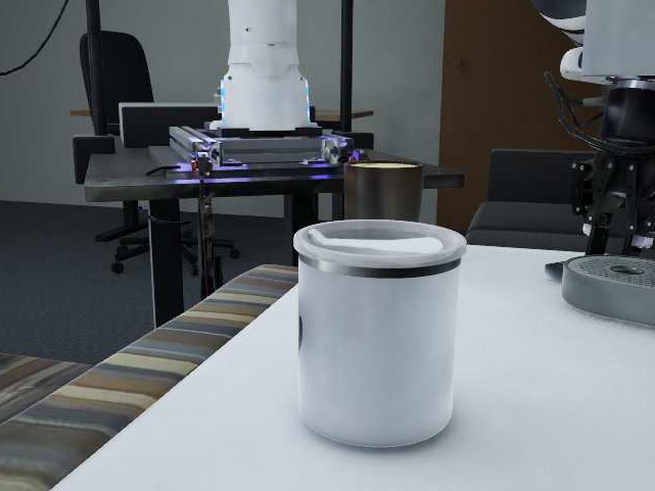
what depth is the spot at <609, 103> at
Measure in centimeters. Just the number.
67.7
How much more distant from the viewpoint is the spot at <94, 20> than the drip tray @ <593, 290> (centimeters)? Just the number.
79.4
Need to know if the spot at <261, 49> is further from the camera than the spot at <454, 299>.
yes
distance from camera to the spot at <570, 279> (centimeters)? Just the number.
59.1
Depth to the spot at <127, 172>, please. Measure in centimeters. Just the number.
111.2
